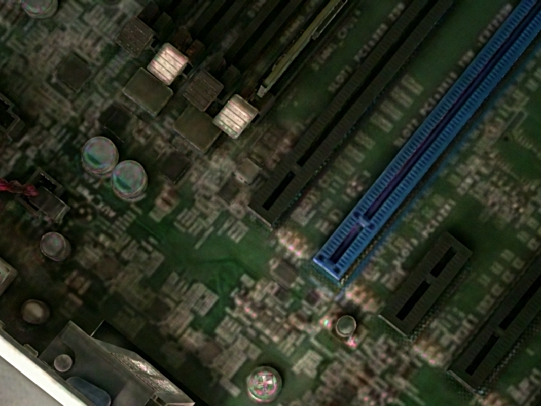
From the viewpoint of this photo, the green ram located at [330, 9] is thirty-eight centimetres away.
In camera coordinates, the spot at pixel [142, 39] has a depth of forty centimetres.
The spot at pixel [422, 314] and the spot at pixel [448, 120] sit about five centimetres from each other.
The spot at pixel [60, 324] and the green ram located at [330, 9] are ten centimetres apart.
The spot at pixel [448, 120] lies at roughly forty-one centimetres from the camera.
